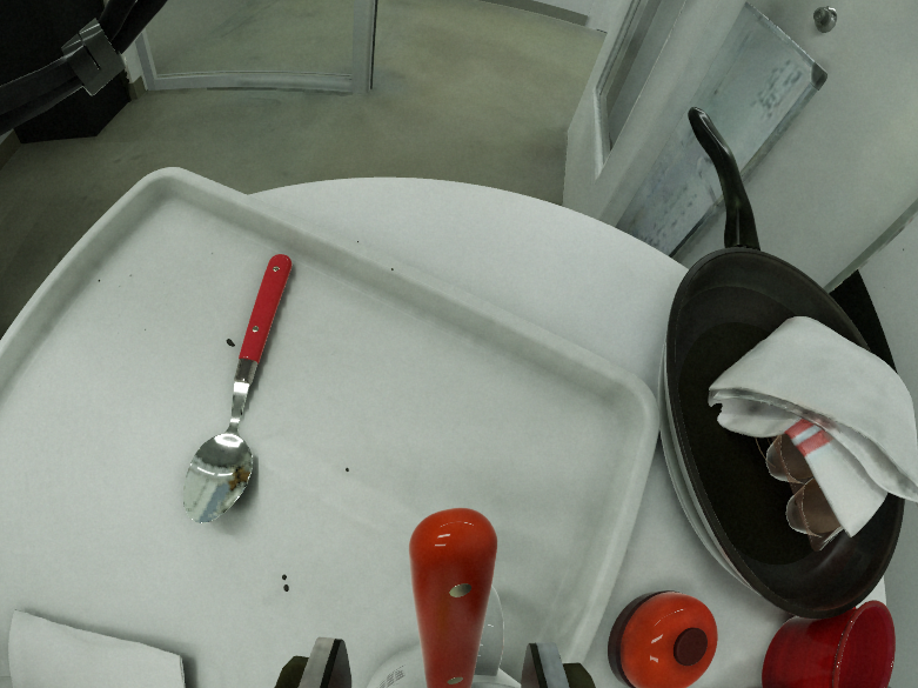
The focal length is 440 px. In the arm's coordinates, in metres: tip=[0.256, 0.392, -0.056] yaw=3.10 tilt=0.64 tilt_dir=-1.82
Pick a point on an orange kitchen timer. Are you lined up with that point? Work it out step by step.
Orange kitchen timer: pixel (684, 628)
Spot straight below the gripper: (431, 652)
Offset right in the image ~ 0.153 m
Offset up in the image ~ -0.023 m (as if seen from straight overhead; perspective puts the point's pixel above the landing spot)
Image right, in the arm's axes = (cos(yaw), sin(yaw)) = (cos(3.10), sin(3.10)) = (-0.999, 0.042)
Image up, in the arm's axes = (-sin(yaw), cos(yaw)) = (-0.042, -0.999)
Move = offset right * image right + offset up * image up = 0.153 * (-0.999, 0.042) + (-0.023) * (-0.042, -0.999) = (-0.152, 0.029) m
New position = tip + move = (0.256, 0.392) + (-0.152, 0.029) = (0.104, 0.421) m
Length of the move = sqrt((-0.152)**2 + 0.029**2) = 0.155 m
Lined up (within 0.02 m)? 0.155 >= 0.02, so no
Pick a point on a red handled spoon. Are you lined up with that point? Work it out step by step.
Red handled spoon: pixel (228, 479)
Spot straight below the gripper: (431, 652)
Offset right in the image ~ -0.105 m
Offset up in the image ~ 0.067 m
Image right, in the arm's axes = (cos(yaw), sin(yaw)) = (cos(3.10), sin(3.10)) = (-0.999, 0.042)
Image up, in the arm's axes = (-sin(yaw), cos(yaw)) = (-0.042, -0.999)
Move = offset right * image right + offset up * image up = -0.105 * (-0.999, 0.042) + 0.067 * (-0.042, -0.999) = (0.102, -0.071) m
New position = tip + move = (0.256, 0.392) + (0.102, -0.071) = (0.358, 0.321) m
Length of the move = sqrt(0.102**2 + (-0.071)**2) = 0.124 m
Lined up (within 0.02 m)? 0.124 >= 0.02, so no
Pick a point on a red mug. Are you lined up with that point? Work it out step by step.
Red mug: pixel (822, 654)
Spot straight below the gripper: (431, 652)
Offset right in the image ~ 0.261 m
Offset up in the image ~ -0.071 m
Image right, in the arm's axes = (cos(yaw), sin(yaw)) = (cos(3.10), sin(3.10)) = (-0.999, 0.042)
Image up, in the arm's axes = (-sin(yaw), cos(yaw)) = (-0.042, -0.999)
Move = offset right * image right + offset up * image up = 0.261 * (-0.999, 0.042) + (-0.071) * (-0.042, -0.999) = (-0.258, 0.082) m
New position = tip + move = (0.256, 0.392) + (-0.258, 0.082) = (-0.002, 0.474) m
Length of the move = sqrt((-0.258)**2 + 0.082**2) = 0.271 m
Lined up (within 0.02 m)? 0.271 >= 0.02, so no
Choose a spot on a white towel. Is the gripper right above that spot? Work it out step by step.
White towel: pixel (872, 435)
Spot straight below the gripper: (431, 652)
Offset right in the image ~ 0.292 m
Offset up in the image ~ 0.067 m
Image right, in the arm's axes = (cos(yaw), sin(yaw)) = (cos(3.10), sin(3.10)) = (-0.999, 0.042)
Image up, in the arm's axes = (-sin(yaw), cos(yaw)) = (-0.042, -0.999)
Move = offset right * image right + offset up * image up = 0.292 * (-0.999, 0.042) + 0.067 * (-0.042, -0.999) = (-0.295, -0.055) m
New position = tip + move = (0.256, 0.392) + (-0.295, -0.055) = (-0.039, 0.337) m
Length of the move = sqrt((-0.295)**2 + (-0.055)**2) = 0.300 m
Lined up (within 0.02 m)? 0.300 >= 0.02, so no
